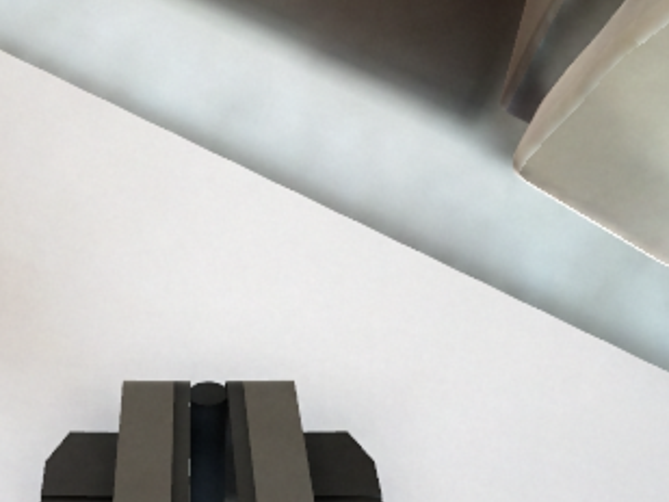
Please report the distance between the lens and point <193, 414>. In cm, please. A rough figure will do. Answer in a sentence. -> Point <193, 414> sits 17 cm from the camera.
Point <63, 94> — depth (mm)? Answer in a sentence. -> Relative to the camera, point <63, 94> sits at a depth of 206 mm.
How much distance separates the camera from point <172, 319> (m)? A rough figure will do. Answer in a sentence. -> Looking through the camera, point <172, 319> is about 0.20 m away.
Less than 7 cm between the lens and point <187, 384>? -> no
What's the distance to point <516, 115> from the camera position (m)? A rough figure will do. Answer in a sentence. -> From the viewpoint of this photo, point <516, 115> is 0.22 m away.
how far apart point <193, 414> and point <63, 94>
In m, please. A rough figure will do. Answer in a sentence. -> The vector from point <193, 414> to point <63, 94> has a length of 0.06 m.
